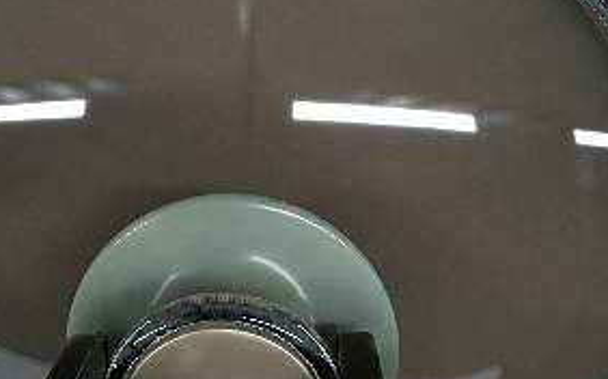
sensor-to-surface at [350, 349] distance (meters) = 0.152
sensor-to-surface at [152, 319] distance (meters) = 0.143
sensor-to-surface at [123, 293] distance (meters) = 0.166
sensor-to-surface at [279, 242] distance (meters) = 0.165
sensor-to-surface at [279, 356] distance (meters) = 0.143
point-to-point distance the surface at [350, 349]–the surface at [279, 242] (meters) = 0.027
